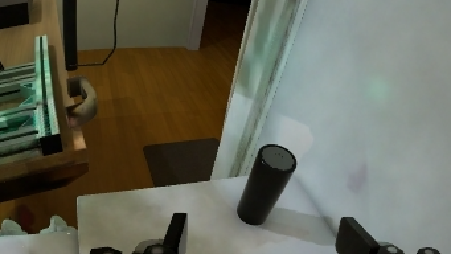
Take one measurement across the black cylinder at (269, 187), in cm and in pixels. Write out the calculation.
Real span: about 3.7 cm
Edge pixels: (248, 176), (281, 193)
Span in pixels = sqrt((281 - 248)^2 + (193 - 176)^2) = 37 px
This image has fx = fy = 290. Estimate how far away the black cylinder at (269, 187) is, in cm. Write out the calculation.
Depth = focal length * real span / span in pixels = 290 * 3.7 / 37 = 29.0 cm
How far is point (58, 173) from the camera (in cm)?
49.1
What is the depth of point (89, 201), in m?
0.300
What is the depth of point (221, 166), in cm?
60.3
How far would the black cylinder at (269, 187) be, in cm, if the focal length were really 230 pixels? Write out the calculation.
Depth = focal length * real span / span in pixels = 230 * 3.7 / 37 = 23.0 cm
